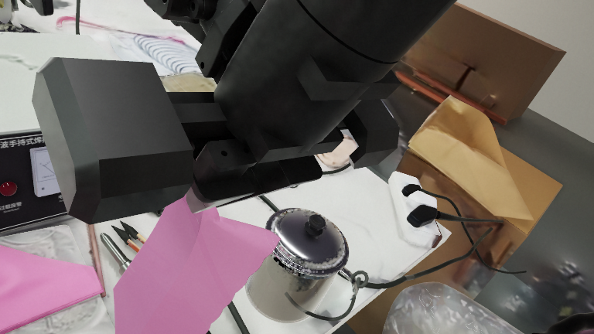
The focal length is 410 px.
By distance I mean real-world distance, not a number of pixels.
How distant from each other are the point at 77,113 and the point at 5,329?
35.1cm

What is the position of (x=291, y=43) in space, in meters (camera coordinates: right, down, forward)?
(-0.002, -0.044, 0.145)

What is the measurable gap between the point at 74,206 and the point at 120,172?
2.0 cm

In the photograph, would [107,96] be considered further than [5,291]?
No

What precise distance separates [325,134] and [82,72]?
0.324 ft

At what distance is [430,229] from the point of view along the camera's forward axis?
0.733 meters

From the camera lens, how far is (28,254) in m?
0.437

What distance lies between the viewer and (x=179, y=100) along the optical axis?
0.179m

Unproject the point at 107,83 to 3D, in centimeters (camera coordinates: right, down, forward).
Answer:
(-6.8, -3.0, 14.6)

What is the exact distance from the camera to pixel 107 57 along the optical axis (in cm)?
63.9

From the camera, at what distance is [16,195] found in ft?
1.468

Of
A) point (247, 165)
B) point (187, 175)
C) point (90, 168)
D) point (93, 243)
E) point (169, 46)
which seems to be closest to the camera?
point (90, 168)

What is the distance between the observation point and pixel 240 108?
171 mm

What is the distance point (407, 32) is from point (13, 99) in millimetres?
497

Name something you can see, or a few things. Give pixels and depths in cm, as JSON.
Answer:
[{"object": "silver pot lid", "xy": [308, 240], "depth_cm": 46.2}, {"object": "thin stick", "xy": [93, 245], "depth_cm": 48.8}, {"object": "white power strip", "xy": [421, 214], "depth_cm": 72.1}]

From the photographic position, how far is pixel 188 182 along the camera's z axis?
15.1 cm

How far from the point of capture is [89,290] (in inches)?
16.92

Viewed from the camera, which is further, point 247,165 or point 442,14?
point 247,165
